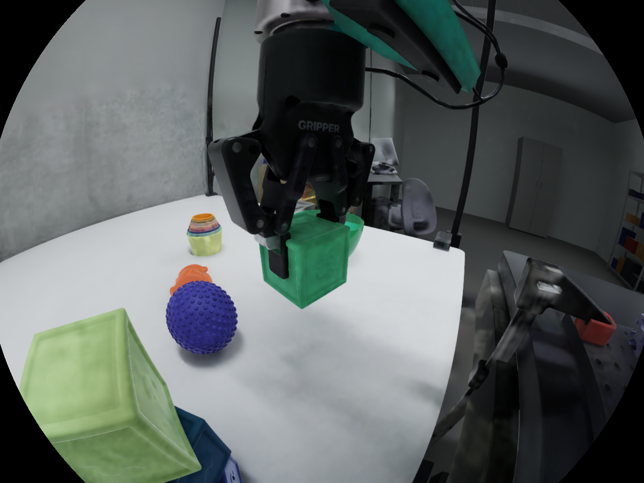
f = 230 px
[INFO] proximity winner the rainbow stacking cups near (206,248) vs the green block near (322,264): green block
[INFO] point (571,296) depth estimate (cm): 8.8
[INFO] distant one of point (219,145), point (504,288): point (504,288)
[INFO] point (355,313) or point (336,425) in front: point (336,425)
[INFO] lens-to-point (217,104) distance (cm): 112.6
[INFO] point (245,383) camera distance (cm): 20.3
